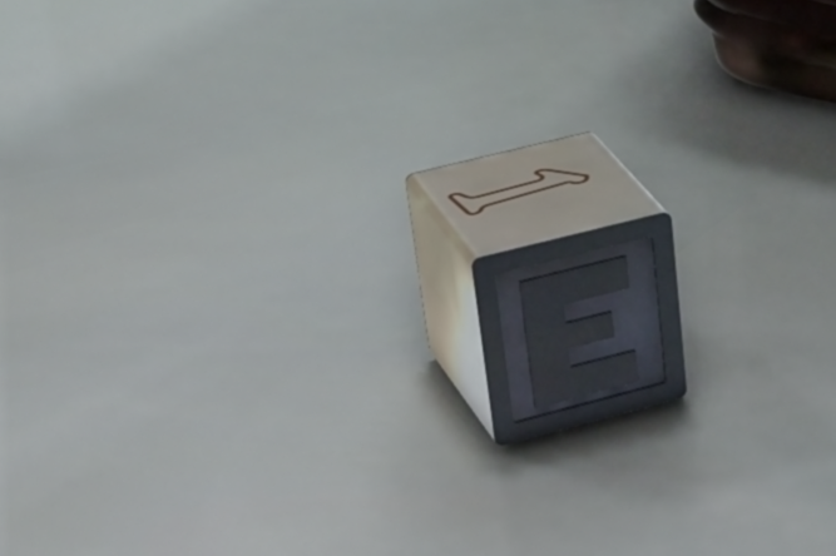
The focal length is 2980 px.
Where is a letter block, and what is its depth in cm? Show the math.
Pixel: (552, 347)
Edges: (518, 147), (583, 424)
Size in pixels = √((583 − 518)² + (424 − 147)²) = 285 px
Physical size ≈ 4.2 cm
Depth = focal length × physical size ÷ size in pixels = 2980 × 4.2 ÷ 285 = 43.9 cm
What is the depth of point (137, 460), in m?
0.428
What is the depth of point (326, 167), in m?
0.504
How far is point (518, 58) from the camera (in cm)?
53.8
